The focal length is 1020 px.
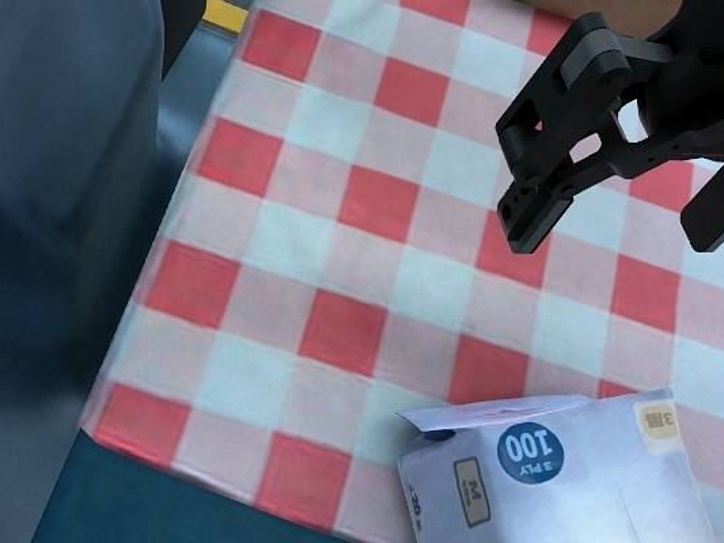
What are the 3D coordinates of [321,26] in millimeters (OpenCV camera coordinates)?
(-24, -146, 608)

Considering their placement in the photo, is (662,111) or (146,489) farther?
(146,489)

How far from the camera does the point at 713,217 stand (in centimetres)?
41.8

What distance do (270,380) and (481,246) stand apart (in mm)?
145

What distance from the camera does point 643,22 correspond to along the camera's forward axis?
2.128ft

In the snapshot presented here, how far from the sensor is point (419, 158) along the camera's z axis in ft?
1.91

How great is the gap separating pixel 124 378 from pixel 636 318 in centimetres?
28.1

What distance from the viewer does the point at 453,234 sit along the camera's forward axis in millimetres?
566

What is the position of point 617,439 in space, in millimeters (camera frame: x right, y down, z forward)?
(109, 71, 431)

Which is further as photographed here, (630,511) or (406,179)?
(406,179)

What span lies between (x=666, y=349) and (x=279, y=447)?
0.741 feet

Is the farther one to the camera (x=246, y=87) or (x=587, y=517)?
(x=246, y=87)

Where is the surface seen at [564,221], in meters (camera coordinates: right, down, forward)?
(0.117, -0.029, 0.587)

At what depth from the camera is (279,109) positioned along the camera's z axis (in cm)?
57.6

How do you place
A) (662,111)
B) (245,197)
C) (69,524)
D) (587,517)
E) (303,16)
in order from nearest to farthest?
(662,111), (587,517), (69,524), (245,197), (303,16)

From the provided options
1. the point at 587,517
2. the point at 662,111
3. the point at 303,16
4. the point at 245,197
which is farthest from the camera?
the point at 303,16

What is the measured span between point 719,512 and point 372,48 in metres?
0.33

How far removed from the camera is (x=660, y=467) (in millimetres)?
429

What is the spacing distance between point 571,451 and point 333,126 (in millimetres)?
245

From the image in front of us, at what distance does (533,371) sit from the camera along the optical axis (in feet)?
1.77

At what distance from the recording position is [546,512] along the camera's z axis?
16.08 inches

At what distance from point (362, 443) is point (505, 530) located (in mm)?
113

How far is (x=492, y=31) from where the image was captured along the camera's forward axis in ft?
2.09
